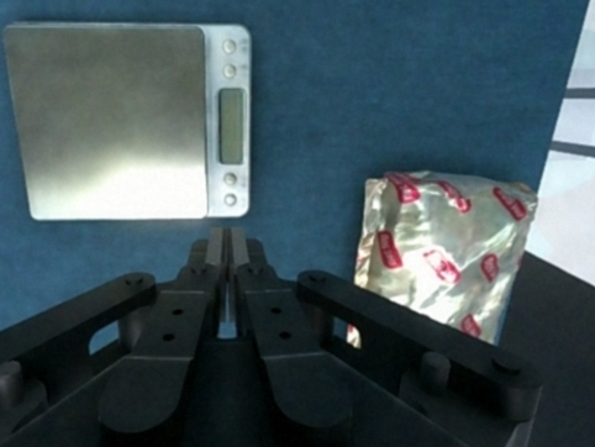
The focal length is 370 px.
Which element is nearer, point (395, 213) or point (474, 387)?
point (474, 387)

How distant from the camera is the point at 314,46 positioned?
0.657ft

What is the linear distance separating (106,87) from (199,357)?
15.3 centimetres

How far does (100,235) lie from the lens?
212 mm

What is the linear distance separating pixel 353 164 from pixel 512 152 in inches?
3.82

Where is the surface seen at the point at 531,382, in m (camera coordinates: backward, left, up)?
(-0.081, -0.043, -0.029)

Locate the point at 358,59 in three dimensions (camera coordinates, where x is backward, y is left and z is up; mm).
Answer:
(-208, -32, 92)

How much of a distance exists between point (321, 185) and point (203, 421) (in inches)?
6.93

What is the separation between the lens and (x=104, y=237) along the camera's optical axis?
0.213 meters

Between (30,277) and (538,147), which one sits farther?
(538,147)

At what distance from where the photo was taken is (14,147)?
186mm

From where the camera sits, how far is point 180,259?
227 mm

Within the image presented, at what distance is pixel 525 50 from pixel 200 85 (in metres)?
0.183

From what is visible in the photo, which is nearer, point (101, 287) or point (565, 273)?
point (101, 287)

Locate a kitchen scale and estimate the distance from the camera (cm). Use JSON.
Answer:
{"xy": [169, 120], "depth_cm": 18.1}

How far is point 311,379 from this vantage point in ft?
0.211

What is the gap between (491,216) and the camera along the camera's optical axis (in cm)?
21.2

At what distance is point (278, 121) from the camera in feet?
0.690
